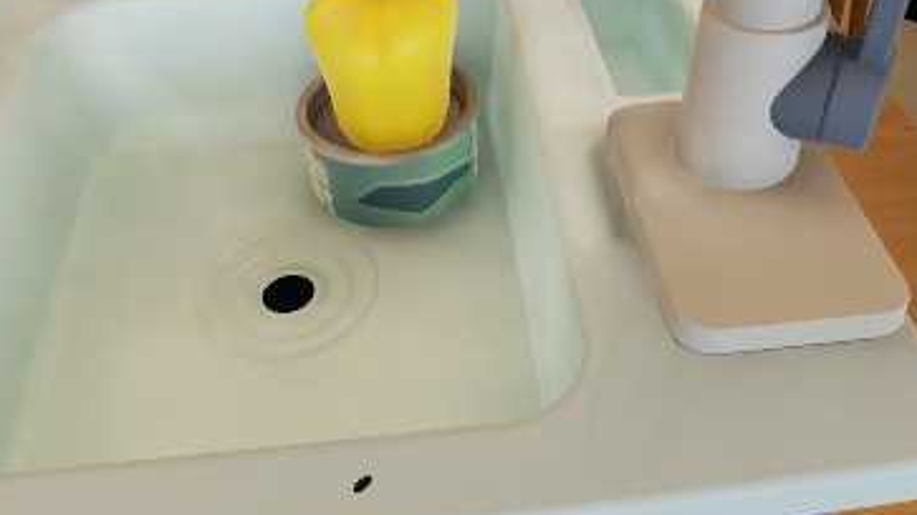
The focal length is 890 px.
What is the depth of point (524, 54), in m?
0.285
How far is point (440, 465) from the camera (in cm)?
18.3
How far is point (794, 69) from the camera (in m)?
0.198
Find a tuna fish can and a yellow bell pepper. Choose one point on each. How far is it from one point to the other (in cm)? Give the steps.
Tuna fish can: at (413, 185), depth ≈ 30.5 cm
Yellow bell pepper: at (400, 31), depth ≈ 26.7 cm
Gap across the image ≈ 4.1 cm
Depth gap = 30.5 − 26.7 = 3.8 cm
Distance = √(gap across the image² + depth gap²) = √(4.1² + 3.8²) = 5.6 cm
